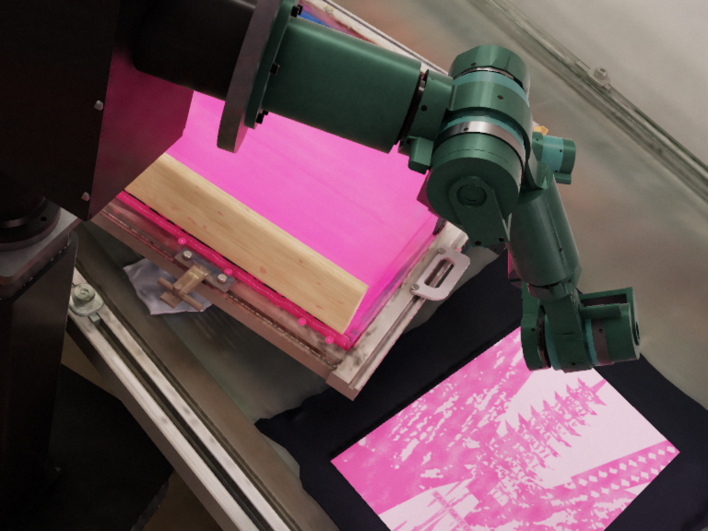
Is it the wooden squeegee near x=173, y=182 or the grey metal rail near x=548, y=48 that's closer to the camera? the wooden squeegee
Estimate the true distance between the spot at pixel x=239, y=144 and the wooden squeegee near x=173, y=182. ~50 centimetres
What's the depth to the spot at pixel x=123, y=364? ~126 centimetres
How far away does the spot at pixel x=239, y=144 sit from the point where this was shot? ~81 centimetres
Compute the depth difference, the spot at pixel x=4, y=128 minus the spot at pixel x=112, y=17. ~13 centimetres
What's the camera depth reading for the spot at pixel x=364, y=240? ~146 centimetres
